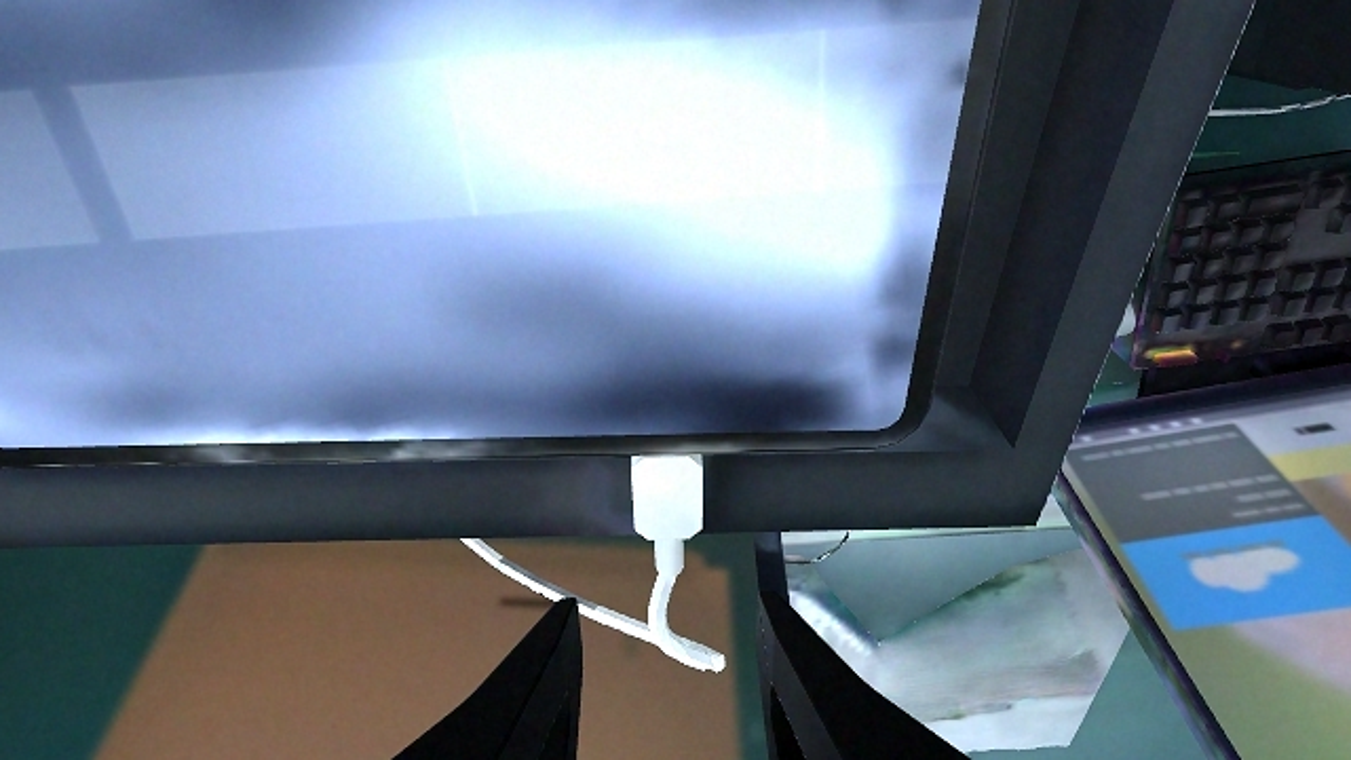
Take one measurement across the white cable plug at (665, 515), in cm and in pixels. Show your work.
True size ≈ 1.3 cm
Edge pixels: (633, 515), (702, 515)
Apparent size = 702 - 633 = 69 px
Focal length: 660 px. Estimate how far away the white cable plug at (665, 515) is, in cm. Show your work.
Distance = focal length · true size / apparent size = 660 · 1.3 / 69 = 12.4 cm
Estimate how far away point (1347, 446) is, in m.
0.367
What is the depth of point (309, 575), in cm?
38.7
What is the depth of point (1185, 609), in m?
0.323
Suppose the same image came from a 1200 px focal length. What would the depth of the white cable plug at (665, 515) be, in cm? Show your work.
Distance = focal length · true size / apparent size = 1200 · 1.3 / 69 = 22.6 cm
